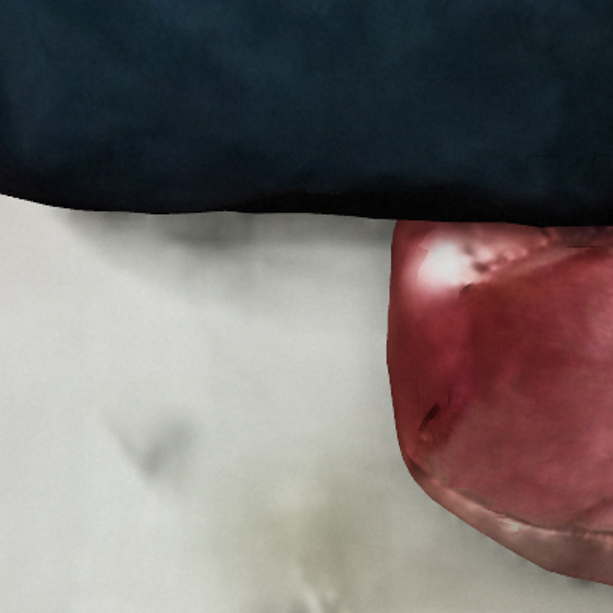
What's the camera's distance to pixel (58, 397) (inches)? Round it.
As far as I can tell, pixel (58, 397) is 8 inches from the camera.

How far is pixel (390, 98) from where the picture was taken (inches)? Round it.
In camera coordinates, pixel (390, 98) has a depth of 6 inches.

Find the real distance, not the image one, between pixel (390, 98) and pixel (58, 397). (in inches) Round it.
From pixel (390, 98) to pixel (58, 397) it is 4 inches.

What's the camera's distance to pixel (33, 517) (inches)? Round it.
From where the picture was taken, pixel (33, 517) is about 8 inches away.

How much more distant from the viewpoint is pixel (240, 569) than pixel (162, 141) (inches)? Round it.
Taking pixel (162, 141) as the reference, pixel (240, 569) is farther away by 2 inches.

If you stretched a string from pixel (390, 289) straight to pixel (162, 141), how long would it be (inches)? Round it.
The real-world distance between pixel (390, 289) and pixel (162, 141) is approximately 3 inches.

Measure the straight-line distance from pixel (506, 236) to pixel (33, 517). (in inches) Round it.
Pixel (506, 236) and pixel (33, 517) sit about 5 inches from each other.

